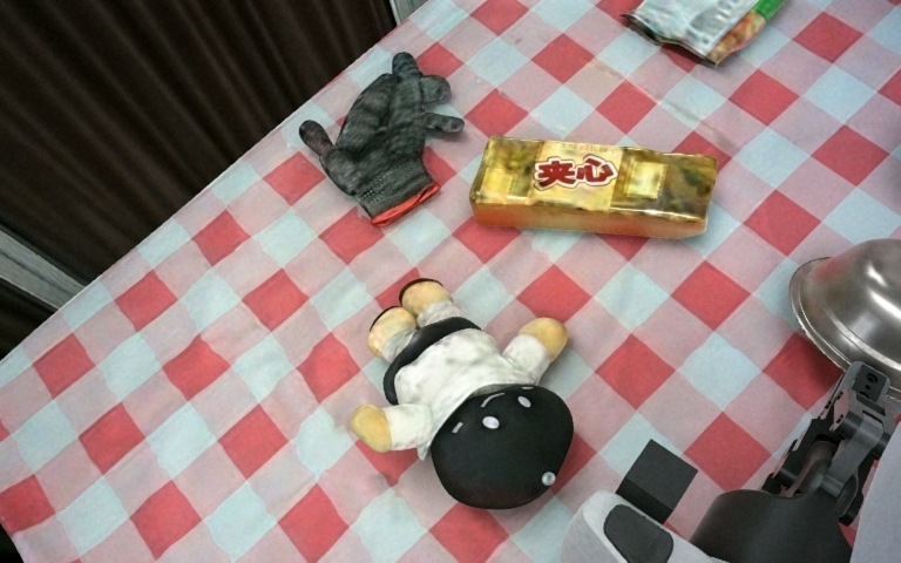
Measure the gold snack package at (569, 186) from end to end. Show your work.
Actual size ≈ 17.0 cm
Endpoints: (474, 179), (710, 198)
Size in the image = √((710 - 474)² + (198 - 179)²) = 237 px
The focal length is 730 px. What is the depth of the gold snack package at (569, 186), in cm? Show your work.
Distance = focal length · actual size / size in the image = 730 · 17.0 / 237 = 52.4 cm
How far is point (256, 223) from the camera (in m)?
0.617
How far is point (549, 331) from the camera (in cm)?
50.8
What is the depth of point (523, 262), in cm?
56.4
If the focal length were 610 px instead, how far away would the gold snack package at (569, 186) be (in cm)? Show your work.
Distance = focal length · actual size / size in the image = 610 · 17.0 / 237 = 43.8 cm
